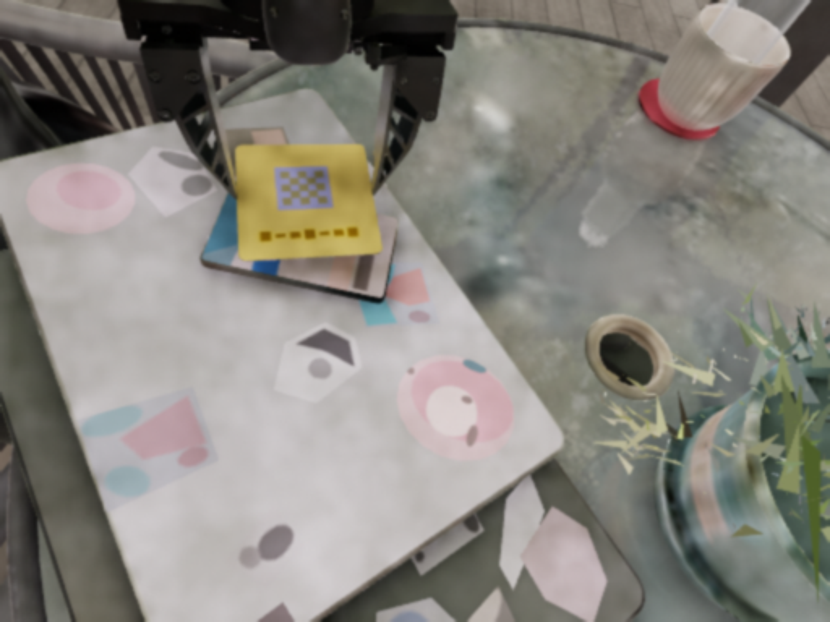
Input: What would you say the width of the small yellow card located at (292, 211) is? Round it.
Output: 8 cm
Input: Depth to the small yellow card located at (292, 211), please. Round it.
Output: Depth: 30 cm.
